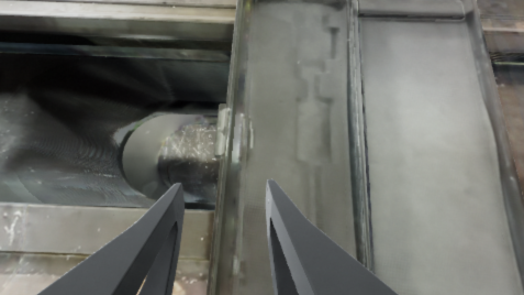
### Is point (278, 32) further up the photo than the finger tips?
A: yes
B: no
A

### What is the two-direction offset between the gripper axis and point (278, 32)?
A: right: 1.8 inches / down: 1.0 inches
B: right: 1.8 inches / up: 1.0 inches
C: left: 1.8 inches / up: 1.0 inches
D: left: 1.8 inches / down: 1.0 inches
B

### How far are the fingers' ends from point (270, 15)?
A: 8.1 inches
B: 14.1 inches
A

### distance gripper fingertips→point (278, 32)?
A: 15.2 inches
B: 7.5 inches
B

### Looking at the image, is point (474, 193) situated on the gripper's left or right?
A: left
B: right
B

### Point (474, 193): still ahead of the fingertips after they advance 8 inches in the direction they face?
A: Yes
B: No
B

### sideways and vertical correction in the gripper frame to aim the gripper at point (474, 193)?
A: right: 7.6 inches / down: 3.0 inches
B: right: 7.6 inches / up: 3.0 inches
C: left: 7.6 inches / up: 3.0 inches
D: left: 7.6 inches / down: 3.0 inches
A

